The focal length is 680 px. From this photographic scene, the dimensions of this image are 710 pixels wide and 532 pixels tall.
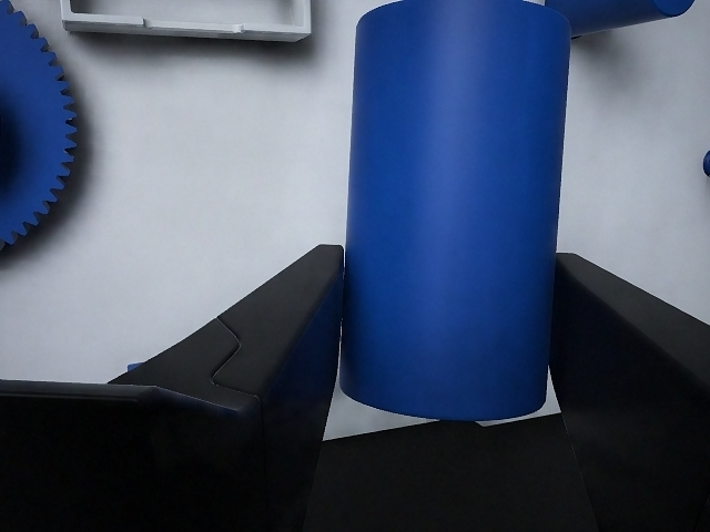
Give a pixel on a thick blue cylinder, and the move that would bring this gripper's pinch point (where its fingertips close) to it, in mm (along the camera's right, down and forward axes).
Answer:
[421,326], offset (-4, 6, -19)

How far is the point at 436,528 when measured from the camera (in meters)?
0.224

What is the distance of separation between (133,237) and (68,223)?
0.050 ft

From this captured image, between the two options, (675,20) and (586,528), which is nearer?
(675,20)

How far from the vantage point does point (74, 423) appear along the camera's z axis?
0.123 ft

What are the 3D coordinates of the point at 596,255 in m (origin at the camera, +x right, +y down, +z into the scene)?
(0.072, -0.003, 0.203)

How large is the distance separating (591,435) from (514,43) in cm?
5.3

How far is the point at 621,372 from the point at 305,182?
114 millimetres

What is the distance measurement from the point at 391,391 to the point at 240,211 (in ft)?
0.302

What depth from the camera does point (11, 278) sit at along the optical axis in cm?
15.8

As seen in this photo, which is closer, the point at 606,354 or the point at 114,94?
the point at 606,354

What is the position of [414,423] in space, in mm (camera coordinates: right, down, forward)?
(18, 48, 206)

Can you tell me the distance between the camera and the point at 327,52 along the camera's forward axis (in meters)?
0.176

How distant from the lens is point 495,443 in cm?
22.7

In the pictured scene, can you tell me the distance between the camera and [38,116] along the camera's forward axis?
0.145 m

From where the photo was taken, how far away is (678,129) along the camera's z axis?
0.675 ft

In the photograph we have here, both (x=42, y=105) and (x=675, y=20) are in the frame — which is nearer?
(x=42, y=105)

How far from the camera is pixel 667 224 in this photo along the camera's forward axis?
0.692 feet
